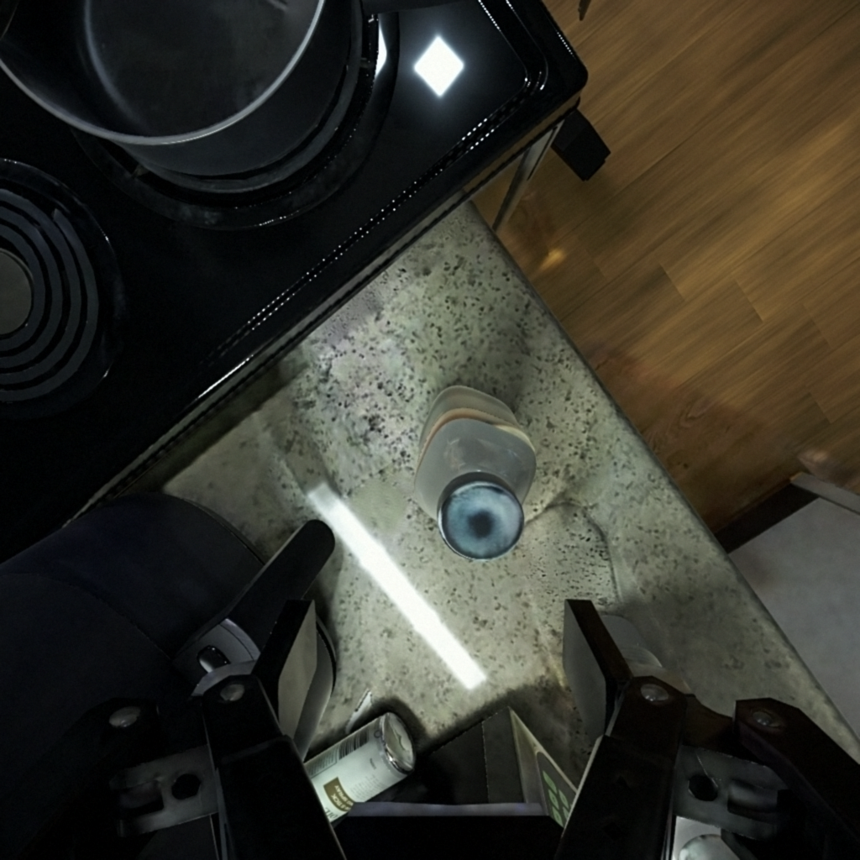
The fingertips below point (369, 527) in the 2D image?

Yep.

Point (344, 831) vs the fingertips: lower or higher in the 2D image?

Lower.

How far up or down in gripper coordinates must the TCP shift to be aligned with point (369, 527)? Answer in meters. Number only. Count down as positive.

0.076

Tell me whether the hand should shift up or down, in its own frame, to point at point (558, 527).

down

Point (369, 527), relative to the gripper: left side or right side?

left

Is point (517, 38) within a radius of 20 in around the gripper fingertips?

Yep.

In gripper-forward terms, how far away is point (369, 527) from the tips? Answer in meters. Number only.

0.290

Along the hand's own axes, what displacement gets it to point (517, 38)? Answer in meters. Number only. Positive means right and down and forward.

[0.053, -0.272, 0.224]

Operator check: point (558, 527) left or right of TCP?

right

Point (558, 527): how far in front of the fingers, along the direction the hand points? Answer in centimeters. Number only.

28.5

